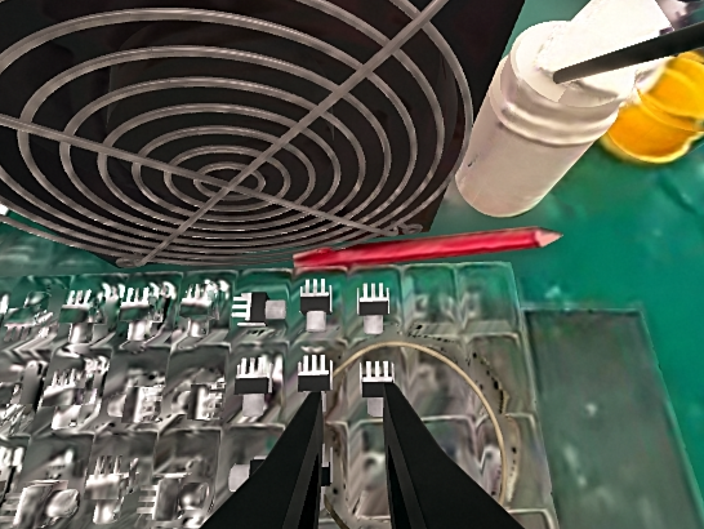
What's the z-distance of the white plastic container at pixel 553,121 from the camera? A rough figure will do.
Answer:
That's 10 centimeters.
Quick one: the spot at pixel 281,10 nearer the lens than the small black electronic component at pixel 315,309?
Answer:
Yes
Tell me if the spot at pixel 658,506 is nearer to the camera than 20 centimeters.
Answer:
Yes
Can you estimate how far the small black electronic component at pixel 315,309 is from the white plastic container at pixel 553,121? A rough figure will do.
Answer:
~9 centimeters
